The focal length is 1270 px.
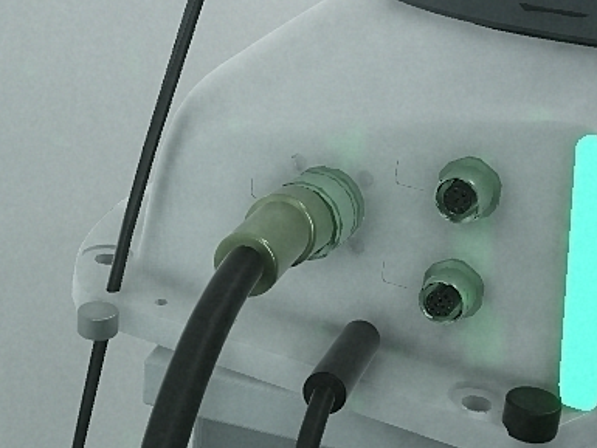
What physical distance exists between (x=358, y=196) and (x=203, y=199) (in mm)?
52

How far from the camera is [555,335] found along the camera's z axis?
0.346m

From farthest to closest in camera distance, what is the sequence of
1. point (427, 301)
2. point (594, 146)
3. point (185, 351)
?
point (427, 301), point (594, 146), point (185, 351)

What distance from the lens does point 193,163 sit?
379mm

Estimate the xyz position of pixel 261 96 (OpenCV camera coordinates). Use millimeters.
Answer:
(-11, -37, 370)

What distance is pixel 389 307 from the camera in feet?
1.200

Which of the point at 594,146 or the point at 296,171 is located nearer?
the point at 594,146

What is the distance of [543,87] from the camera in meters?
0.334

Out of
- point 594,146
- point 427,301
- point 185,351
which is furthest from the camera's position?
point 427,301

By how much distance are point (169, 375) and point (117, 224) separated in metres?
0.172

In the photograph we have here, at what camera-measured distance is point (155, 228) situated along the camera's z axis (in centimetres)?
39.3

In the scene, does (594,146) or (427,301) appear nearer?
(594,146)

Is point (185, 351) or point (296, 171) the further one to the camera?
point (296, 171)

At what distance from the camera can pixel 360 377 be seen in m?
0.341

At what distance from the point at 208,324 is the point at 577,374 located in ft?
0.383

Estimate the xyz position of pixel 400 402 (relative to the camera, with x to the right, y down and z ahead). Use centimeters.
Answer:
(2.8, 4.8, 34.5)

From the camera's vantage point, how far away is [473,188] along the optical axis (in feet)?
1.087

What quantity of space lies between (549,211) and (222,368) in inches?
4.10

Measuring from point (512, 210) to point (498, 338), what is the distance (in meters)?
0.038

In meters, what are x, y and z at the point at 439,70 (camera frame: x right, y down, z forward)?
(0.038, -0.041, 0.345)

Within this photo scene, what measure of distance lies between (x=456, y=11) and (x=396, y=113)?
3.2cm

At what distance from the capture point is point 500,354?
1.166 feet

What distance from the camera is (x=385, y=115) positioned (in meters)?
0.349
